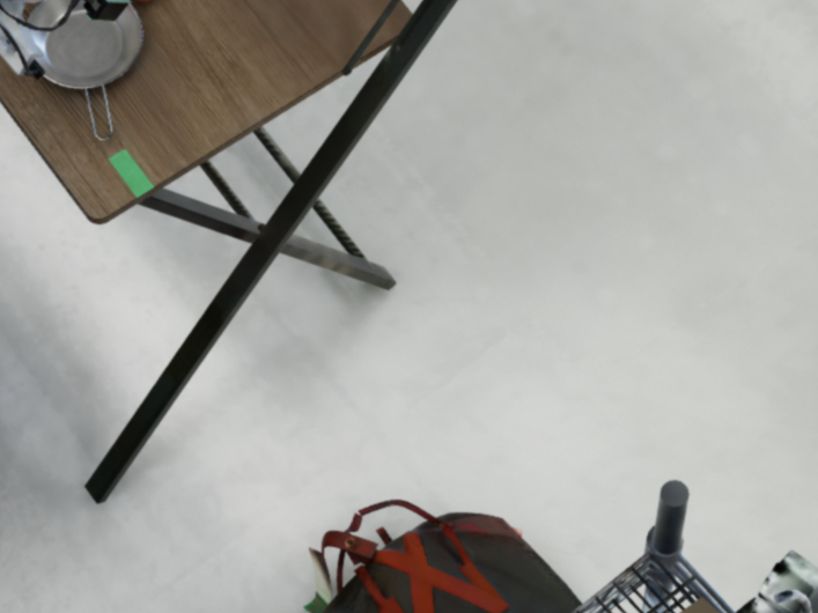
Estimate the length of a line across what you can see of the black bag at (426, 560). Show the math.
Real span ~ 28.6 cm
Edge pixels: (312, 560), (543, 560)
Span in the image = 543 - 312 = 231 px
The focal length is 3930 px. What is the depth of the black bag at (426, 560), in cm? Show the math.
Depth = focal length * real span / span in the image = 3930 * 28.6 / 231 = 486.6 cm
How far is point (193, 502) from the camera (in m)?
5.032
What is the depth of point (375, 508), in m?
4.924
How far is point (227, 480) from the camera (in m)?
5.045
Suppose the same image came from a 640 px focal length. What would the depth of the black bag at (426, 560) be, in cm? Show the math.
Depth = focal length * real span / span in the image = 640 * 28.6 / 231 = 79.2 cm
